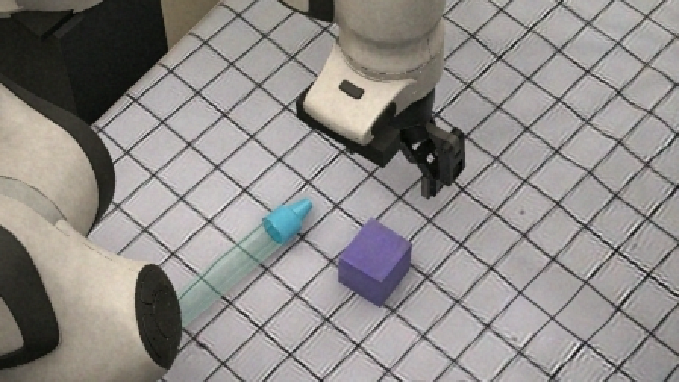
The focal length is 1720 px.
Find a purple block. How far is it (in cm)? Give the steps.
Location: (375, 270)
Edge pixels: (354, 292), (394, 232)
Span in the image = √((394 - 354)² + (292 - 232)²) = 72 px
Real span ≈ 7.2 cm
Depth = focal length × real span / span in the image = 1720 × 7.2 / 72 = 172.0 cm
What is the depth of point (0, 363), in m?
1.097
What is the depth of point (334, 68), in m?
1.419
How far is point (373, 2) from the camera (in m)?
1.326
